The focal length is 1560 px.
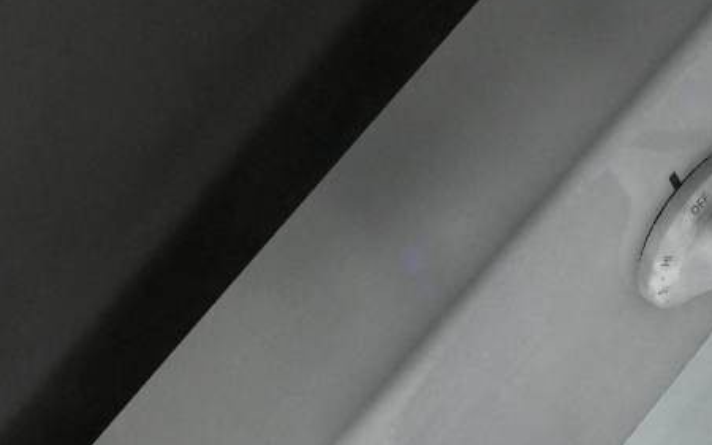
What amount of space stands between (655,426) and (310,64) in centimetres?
26.9

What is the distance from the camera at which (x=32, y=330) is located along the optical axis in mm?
443

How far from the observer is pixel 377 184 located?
0.42 m

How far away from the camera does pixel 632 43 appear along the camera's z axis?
0.41 m

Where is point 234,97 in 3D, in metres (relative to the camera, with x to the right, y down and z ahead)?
(-0.035, -0.036, 0.451)

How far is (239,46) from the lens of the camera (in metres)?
0.43

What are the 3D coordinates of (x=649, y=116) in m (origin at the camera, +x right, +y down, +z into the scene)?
(0.078, -0.028, 0.412)

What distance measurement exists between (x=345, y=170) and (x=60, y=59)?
3.58 inches

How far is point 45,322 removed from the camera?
0.45 m

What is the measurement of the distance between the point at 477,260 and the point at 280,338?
0.06 metres

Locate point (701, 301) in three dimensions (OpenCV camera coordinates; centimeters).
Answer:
(11.2, 2.6, 50.7)

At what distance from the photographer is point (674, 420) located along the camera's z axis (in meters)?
0.67

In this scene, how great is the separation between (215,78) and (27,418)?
127 millimetres

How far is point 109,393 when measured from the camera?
52.2cm

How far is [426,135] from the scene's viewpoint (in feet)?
1.37

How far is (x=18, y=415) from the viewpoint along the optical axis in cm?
47.3
